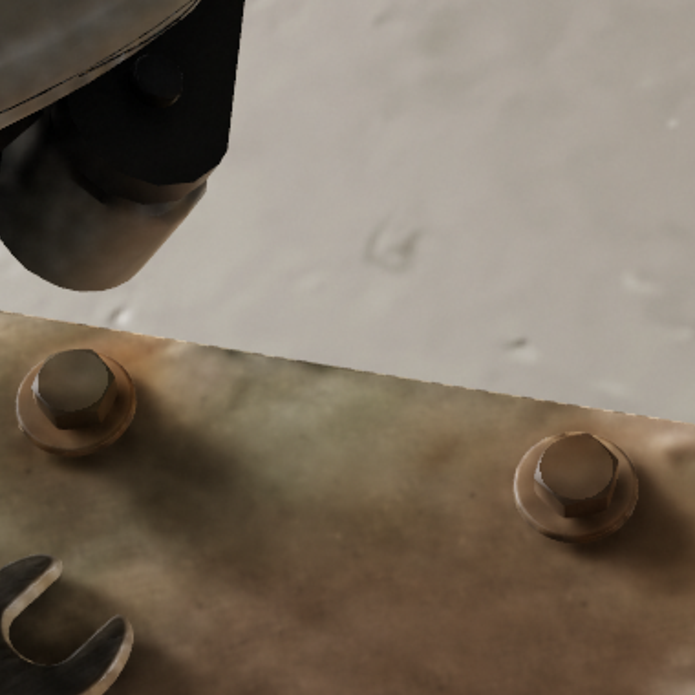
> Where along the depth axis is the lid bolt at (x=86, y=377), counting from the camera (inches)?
~22.8 in
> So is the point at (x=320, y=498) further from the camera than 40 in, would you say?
no
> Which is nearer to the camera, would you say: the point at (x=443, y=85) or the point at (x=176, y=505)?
the point at (x=176, y=505)
